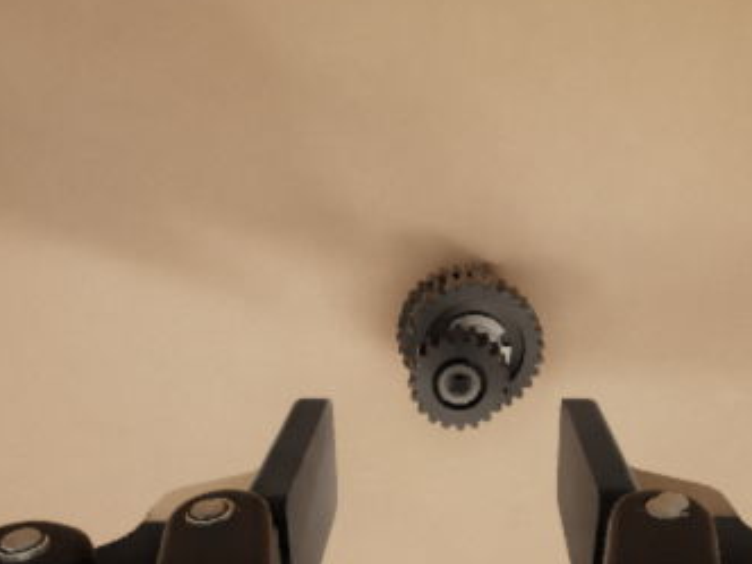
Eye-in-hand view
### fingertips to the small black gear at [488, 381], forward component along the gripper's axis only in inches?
1.1 in

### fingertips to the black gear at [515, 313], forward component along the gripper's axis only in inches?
1.5 in

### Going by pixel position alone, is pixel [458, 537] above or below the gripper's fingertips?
below

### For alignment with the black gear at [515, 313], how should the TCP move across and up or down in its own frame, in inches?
right by 0.6 in; up by 0.6 in

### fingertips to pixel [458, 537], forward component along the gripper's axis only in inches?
2.3 in

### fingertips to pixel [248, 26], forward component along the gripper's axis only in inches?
2.3 in

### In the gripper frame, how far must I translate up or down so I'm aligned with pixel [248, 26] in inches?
up by 3.0 in

